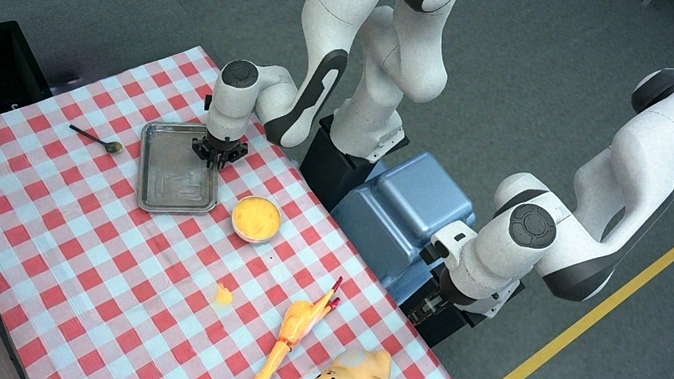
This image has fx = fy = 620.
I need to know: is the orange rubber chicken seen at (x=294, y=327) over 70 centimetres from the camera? yes
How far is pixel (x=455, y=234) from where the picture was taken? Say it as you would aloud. one hundred centimetres
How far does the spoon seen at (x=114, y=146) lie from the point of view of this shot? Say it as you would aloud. one hundred forty-five centimetres
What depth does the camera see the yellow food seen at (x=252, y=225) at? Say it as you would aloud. one hundred forty-two centimetres
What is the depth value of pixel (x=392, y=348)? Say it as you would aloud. one hundred forty-two centimetres
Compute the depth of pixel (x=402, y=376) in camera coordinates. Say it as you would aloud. one hundred thirty-nine centimetres
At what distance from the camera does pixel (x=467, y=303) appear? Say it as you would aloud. one hundred two centimetres
